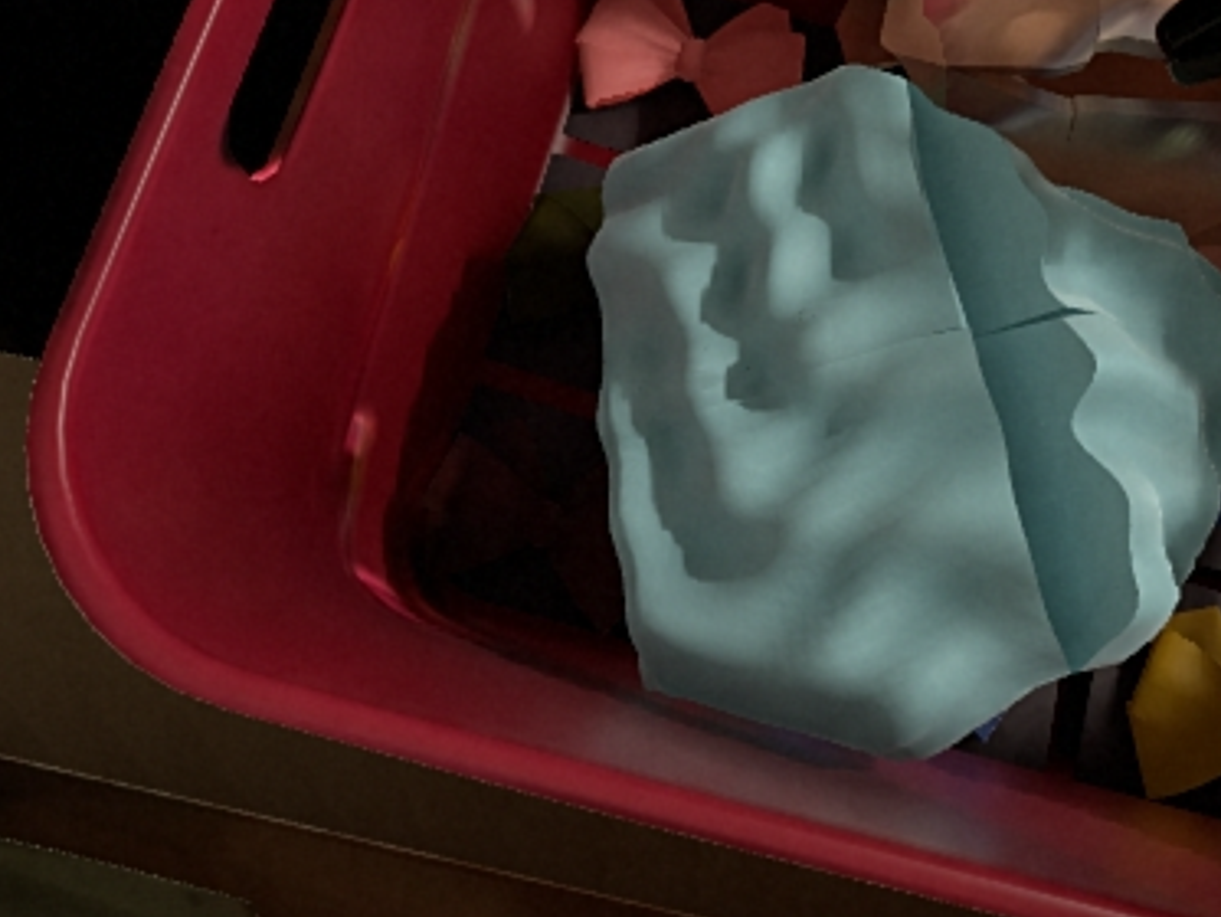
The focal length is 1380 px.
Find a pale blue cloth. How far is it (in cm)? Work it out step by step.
Location: (790, 391)
Edge pixels: (885, 72), (966, 733)
Span in the image = sqrt((966 - 885)^2 + (733 - 72)^2) = 666 px
True span: about 14.3 cm
Depth = focal length * true span / span in the image = 1380 * 14.3 / 666 = 29.6 cm
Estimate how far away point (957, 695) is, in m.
0.258
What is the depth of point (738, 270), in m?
0.307
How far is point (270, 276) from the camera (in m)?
0.278
